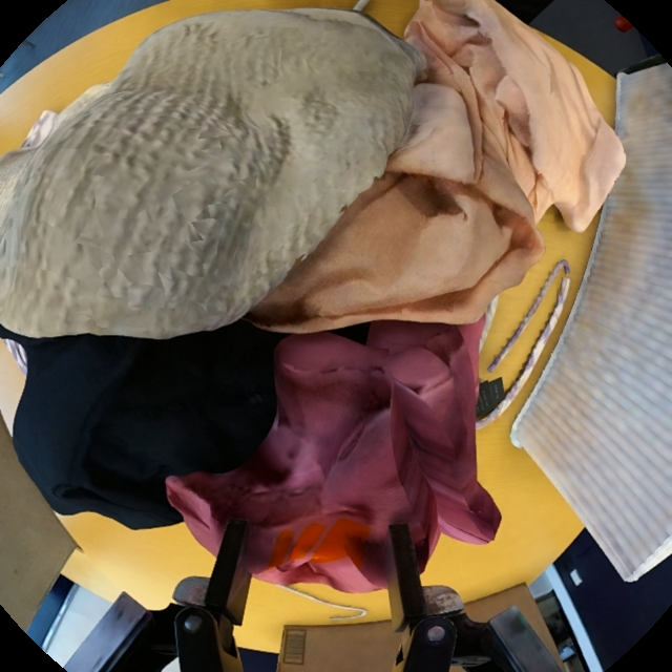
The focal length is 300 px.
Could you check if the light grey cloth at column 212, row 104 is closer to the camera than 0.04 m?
No.
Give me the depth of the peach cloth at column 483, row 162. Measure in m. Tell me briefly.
Around 0.080 m.
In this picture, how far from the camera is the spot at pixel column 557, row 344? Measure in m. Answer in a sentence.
It's about 0.181 m away.
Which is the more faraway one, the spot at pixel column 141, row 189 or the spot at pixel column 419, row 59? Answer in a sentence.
It would be the spot at pixel column 419, row 59.
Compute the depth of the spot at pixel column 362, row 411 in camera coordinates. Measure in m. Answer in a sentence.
It's about 0.098 m away.
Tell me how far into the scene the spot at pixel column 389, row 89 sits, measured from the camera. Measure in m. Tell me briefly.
0.080 m from the camera.
